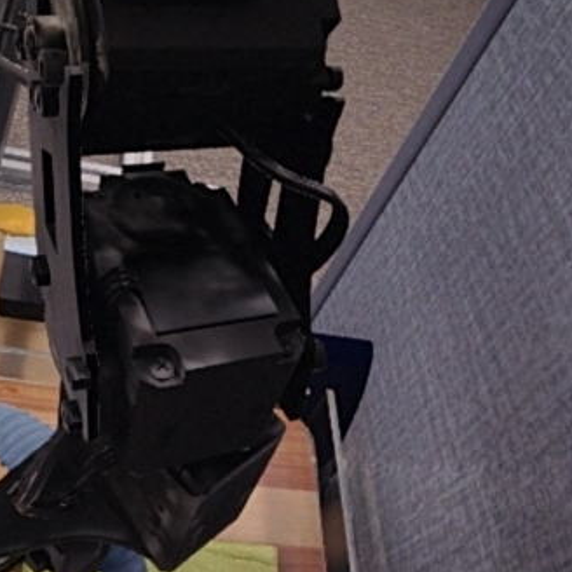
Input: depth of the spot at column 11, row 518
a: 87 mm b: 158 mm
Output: b
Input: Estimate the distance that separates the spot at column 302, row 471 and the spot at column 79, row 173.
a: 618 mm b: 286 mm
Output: b
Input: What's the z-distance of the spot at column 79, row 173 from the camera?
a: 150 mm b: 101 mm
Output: b
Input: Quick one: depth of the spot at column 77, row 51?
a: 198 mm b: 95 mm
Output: b
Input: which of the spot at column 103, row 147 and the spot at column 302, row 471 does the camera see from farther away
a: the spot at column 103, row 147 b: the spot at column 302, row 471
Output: b
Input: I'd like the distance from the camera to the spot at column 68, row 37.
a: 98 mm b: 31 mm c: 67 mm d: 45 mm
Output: a
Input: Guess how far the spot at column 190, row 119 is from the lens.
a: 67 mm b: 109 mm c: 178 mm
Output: b
